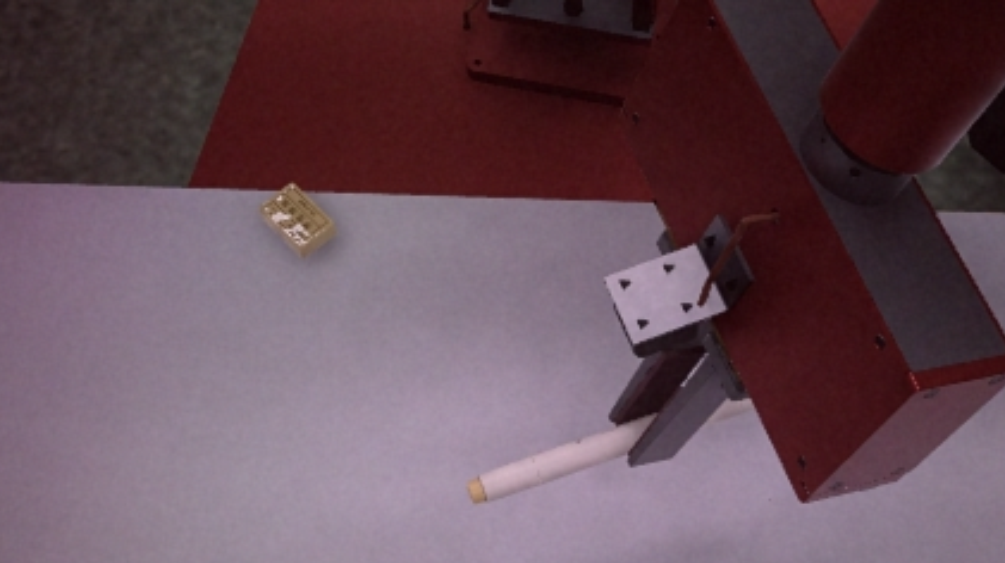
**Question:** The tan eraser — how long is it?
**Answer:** Roughly 3.6 cm.

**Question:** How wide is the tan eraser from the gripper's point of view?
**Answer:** roughly 2.5 cm

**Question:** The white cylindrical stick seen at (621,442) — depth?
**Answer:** I'd say 58.9 cm.

